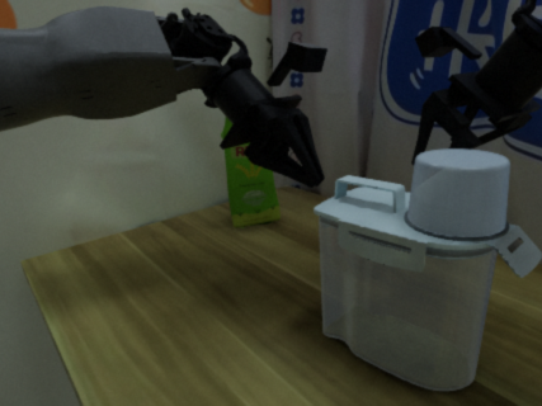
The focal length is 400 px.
The white container lid at (366, 217) lies at roughly thirty-eight centimetres from the camera.
The measuring cup at (447, 193) lies at roughly thirty-two centimetres from the camera.
The clear plastic rice container at (447, 314) lies at roughly thirty-five centimetres from the camera.
The spot at (321, 207) lies at roughly forty-one centimetres from the camera.
The spot at (356, 206) lies at roughly forty-one centimetres from the camera.
The spot at (191, 265) lies at roughly sixty-four centimetres from the camera.
